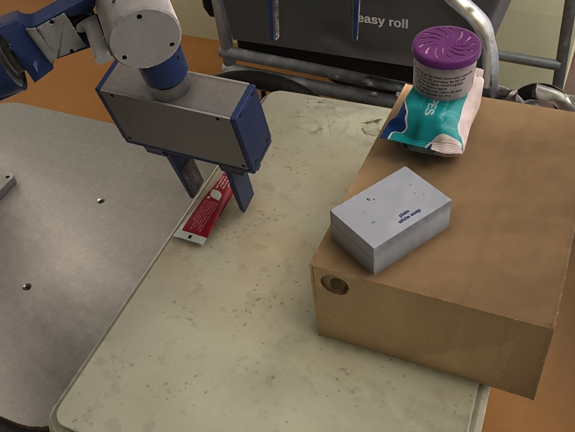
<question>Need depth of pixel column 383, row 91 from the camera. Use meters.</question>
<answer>From the viewpoint of this photo, pixel column 383, row 91 is 1.763 metres away.</answer>
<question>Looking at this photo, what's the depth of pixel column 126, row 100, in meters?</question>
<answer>Pixel column 126, row 100 appears at a camera distance of 0.674 metres.</answer>
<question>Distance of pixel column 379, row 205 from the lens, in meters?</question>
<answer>The camera is separated from pixel column 379, row 205 by 0.606 metres.</answer>
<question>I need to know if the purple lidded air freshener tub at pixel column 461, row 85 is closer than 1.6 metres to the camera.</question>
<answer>yep</answer>
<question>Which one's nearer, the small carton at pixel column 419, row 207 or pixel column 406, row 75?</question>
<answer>Weighing the small carton at pixel column 419, row 207 against pixel column 406, row 75 for camera distance, the nearer is the small carton at pixel column 419, row 207.</answer>
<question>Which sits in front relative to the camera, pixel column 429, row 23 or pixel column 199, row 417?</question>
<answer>Comparing pixel column 429, row 23 and pixel column 199, row 417, the smaller distance from the camera belongs to pixel column 199, row 417.</answer>
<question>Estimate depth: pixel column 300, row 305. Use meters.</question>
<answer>The distance between the camera and pixel column 300, row 305 comes out to 0.713 metres.</answer>
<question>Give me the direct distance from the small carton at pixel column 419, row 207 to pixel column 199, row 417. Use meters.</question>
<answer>Measured point to point, the small carton at pixel column 419, row 207 and pixel column 199, row 417 are 0.269 metres apart.</answer>
